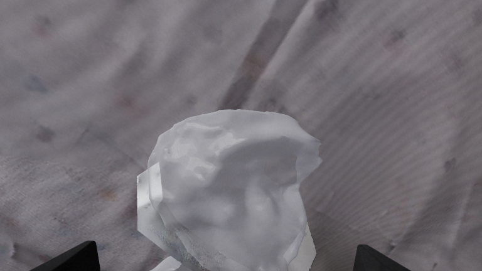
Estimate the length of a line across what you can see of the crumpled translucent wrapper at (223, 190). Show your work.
Actual size ~ 6.7 cm
Opposite edges: (136, 190), (299, 190)
Size in the image = 299 - 136 = 163 px
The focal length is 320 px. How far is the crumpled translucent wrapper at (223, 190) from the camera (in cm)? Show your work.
Distance = focal length * actual size / size in the image = 320 * 6.7 / 163 = 13.2 cm
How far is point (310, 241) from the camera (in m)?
0.137
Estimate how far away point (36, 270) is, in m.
0.083
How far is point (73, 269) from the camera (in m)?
0.093
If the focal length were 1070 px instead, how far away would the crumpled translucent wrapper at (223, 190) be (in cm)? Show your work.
Distance = focal length * actual size / size in the image = 1070 * 6.7 / 163 = 44.0 cm
